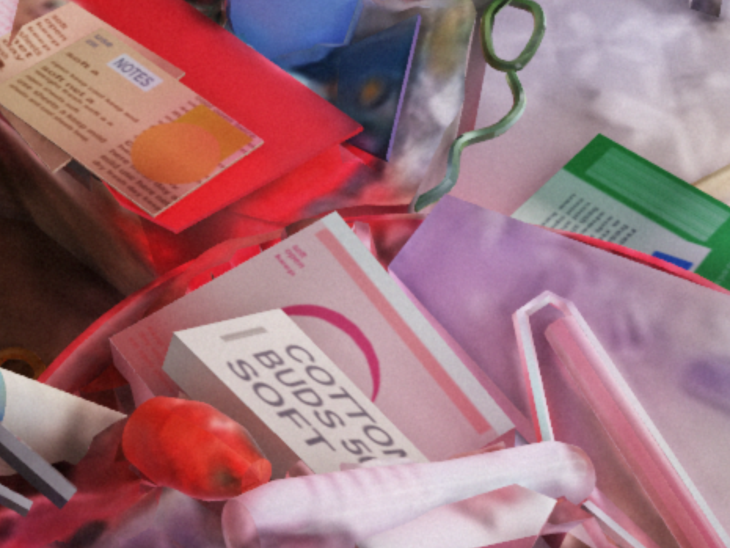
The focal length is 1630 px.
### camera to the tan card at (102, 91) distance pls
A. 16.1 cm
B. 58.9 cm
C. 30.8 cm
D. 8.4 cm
B

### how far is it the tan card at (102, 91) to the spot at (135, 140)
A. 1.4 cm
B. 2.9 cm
B

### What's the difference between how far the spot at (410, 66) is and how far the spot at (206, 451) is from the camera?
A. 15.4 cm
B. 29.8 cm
A

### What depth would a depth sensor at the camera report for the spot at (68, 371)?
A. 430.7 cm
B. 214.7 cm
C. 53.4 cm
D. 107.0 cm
C

